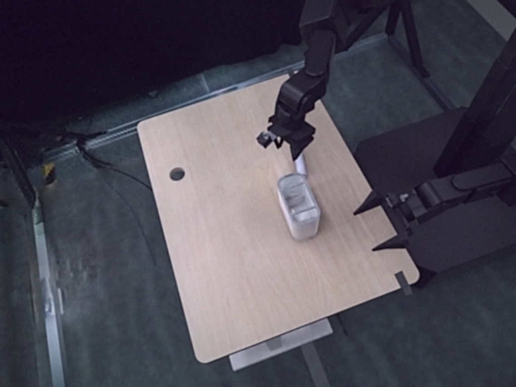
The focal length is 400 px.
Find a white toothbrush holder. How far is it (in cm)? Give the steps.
Position in the image: (306, 205)
Edges: (286, 174), (311, 236)
Apparent span = sqrt((311 - 286)^2 + (236 - 174)^2) = 67 px
True span ≈ 18.0 cm
Depth = focal length * true span / apparent span = 400 * 18.0 / 67 = 107.5 cm
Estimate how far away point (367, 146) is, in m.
1.671
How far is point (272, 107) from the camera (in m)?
1.335
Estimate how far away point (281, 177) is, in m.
1.073
